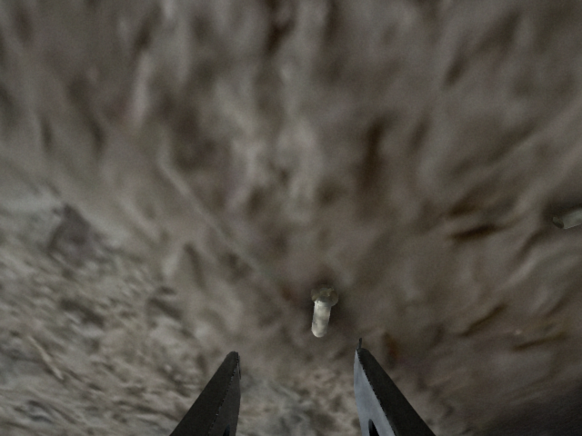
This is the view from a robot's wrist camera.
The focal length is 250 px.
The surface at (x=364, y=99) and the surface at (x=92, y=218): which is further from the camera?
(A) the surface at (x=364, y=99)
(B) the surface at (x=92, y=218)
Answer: B
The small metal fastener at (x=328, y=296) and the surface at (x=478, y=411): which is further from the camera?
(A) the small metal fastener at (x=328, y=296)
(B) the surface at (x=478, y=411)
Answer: B
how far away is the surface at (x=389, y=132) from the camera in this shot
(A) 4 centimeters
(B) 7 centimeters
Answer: B
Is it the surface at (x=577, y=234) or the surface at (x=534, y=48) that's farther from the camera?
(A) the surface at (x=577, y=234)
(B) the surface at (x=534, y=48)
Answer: A
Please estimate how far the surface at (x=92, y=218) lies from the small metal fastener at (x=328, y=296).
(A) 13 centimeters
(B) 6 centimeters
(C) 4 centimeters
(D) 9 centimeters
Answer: D
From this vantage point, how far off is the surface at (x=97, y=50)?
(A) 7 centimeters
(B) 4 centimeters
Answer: A
